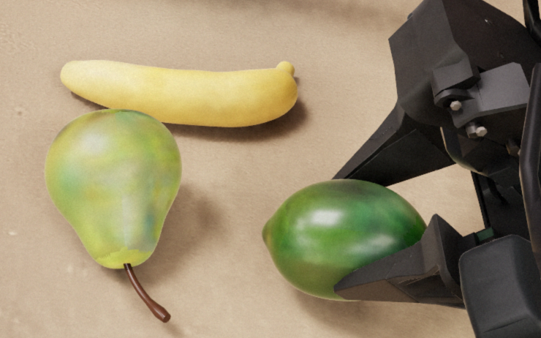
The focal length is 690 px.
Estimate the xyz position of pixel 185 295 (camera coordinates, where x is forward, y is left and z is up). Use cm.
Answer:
(34.8, 4.3, -6.4)

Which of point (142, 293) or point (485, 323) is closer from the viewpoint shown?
point (485, 323)

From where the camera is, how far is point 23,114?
426 millimetres

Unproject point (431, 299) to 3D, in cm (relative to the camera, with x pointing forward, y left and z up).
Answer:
(30.1, -7.1, -5.7)

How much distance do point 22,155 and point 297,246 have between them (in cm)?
18.3

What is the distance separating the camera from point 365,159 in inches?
13.42

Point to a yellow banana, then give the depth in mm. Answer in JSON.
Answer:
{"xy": [269, 98], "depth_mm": 435}

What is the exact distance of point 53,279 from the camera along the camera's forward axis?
34.1 centimetres

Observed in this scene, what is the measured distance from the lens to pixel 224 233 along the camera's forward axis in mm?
384

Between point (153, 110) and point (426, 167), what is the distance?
172mm

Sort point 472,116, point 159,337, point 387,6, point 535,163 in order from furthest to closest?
point 387,6
point 159,337
point 472,116
point 535,163

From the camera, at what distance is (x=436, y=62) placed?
232 millimetres

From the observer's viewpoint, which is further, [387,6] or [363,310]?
[387,6]

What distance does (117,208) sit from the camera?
32.7cm

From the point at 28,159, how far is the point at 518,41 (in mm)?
276

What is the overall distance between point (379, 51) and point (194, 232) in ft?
0.836

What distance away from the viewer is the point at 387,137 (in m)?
0.333

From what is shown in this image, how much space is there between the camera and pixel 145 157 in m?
0.331

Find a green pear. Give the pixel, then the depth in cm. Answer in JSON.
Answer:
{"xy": [120, 156], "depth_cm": 32.6}
